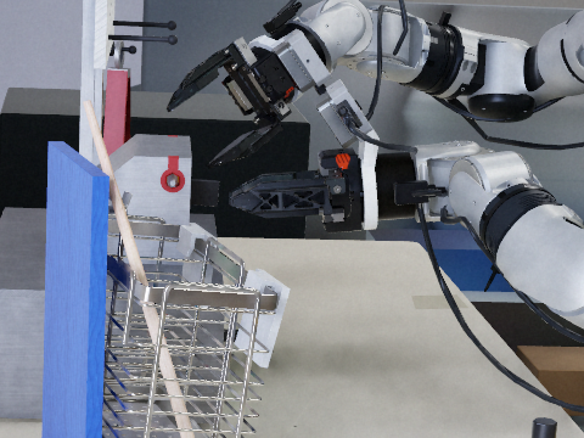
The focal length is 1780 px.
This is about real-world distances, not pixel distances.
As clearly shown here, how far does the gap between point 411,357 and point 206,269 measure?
0.40 meters

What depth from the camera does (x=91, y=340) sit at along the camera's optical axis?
3.383ft

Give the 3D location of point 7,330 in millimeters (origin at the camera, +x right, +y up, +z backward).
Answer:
(-204, -80, -1276)

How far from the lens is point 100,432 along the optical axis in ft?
3.43

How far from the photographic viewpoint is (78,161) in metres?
1.06

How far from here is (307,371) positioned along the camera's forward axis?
1.45 m

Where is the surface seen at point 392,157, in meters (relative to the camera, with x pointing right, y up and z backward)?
(0.079, 0.049, -1.408)

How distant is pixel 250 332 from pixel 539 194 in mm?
344

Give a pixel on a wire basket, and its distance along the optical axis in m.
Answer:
[134, 415], 1.186 m

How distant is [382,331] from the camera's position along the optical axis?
159.1 cm

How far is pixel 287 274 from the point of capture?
5.885ft

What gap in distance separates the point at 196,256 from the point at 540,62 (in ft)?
1.73

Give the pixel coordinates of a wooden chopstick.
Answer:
(125, 226)

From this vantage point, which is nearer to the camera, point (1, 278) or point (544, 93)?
point (1, 278)

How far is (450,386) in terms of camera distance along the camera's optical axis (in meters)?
1.43

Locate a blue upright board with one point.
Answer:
(78, 225)

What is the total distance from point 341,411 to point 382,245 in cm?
61.9

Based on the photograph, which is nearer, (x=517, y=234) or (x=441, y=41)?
(x=517, y=234)

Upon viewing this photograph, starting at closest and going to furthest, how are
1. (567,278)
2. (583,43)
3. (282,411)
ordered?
(567,278) → (282,411) → (583,43)

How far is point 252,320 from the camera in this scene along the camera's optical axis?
106.9 cm
